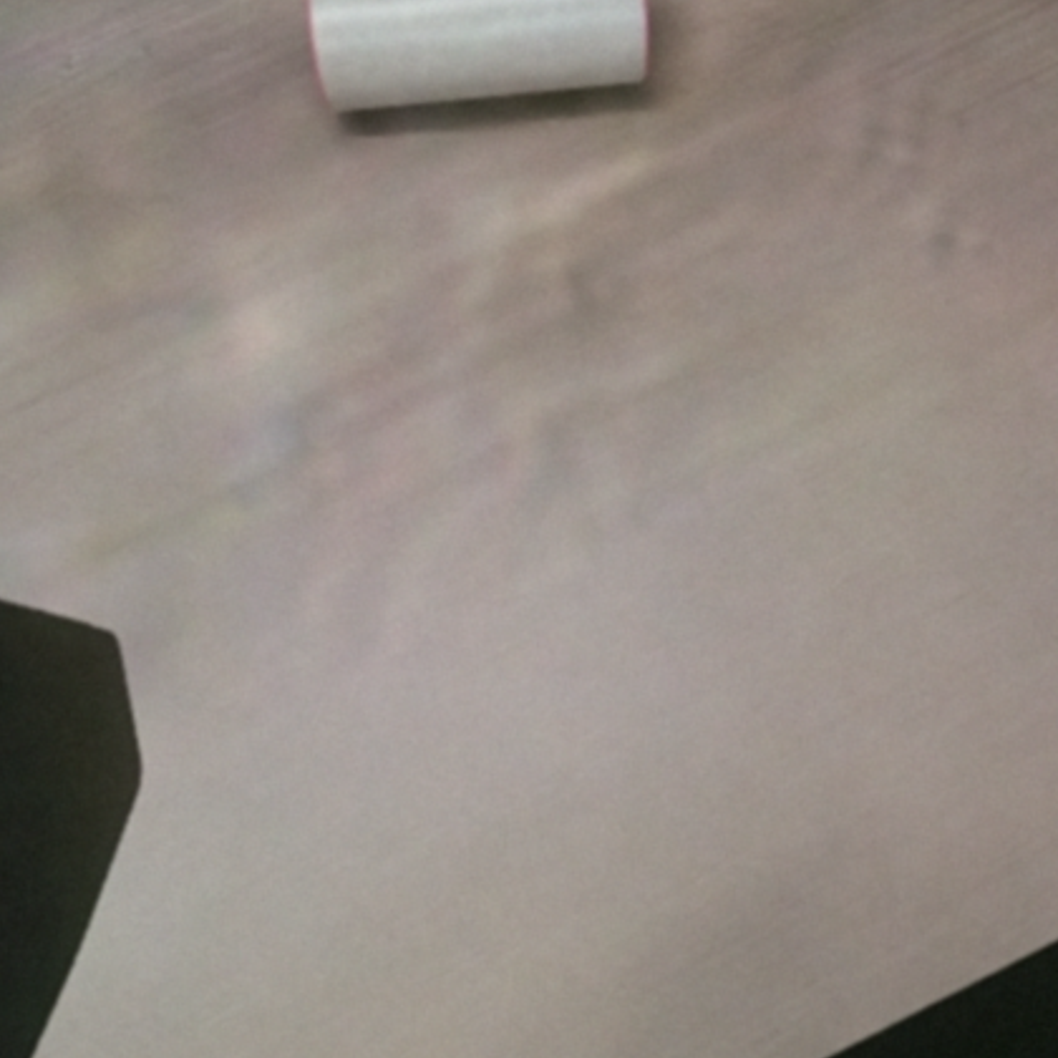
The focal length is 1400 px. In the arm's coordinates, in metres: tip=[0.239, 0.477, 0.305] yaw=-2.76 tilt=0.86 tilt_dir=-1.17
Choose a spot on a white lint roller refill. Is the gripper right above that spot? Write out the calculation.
White lint roller refill: pixel (376, 36)
Going straight down, the gripper lands at: (594, 881)
Gap right in the image ≈ -0.064 m
Gap up in the image ≈ 0.236 m
Image right, in the arm's axes = (cos(yaw), sin(yaw)) = (cos(-2.76), sin(-2.76)) = (-0.928, -0.372)
Image up, in the arm's axes = (-sin(yaw), cos(yaw)) = (0.372, -0.928)
Move = gap right · image right + gap up · image up = -0.064 · (-0.928, -0.372) + 0.236 · (0.372, -0.928) = (0.147, -0.195) m
Target = tip + move = (0.239, 0.477) + (0.147, -0.195) = (0.386, 0.282) m
Length of the move = √(0.147² + (-0.195)²) = 0.244 m
Lined up (within 0.02 m)? 0.244 ≥ 0.02, so no
